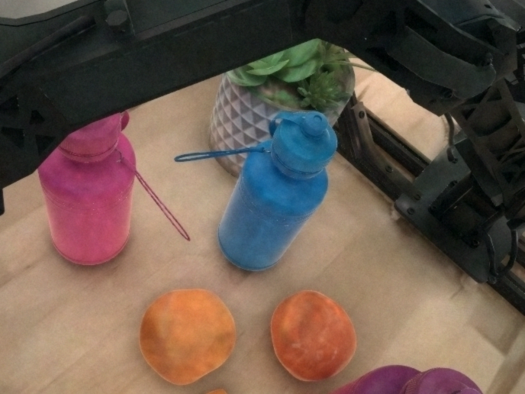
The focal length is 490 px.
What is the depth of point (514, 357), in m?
0.499
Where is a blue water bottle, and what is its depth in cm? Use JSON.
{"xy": [243, 230], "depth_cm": 43.2}
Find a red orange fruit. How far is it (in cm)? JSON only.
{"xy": [297, 324], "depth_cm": 40.4}
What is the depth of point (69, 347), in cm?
41.4
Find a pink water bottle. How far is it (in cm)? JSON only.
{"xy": [85, 191], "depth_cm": 35.0}
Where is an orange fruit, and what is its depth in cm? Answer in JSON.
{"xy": [204, 335], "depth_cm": 37.3}
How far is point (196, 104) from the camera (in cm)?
59.6
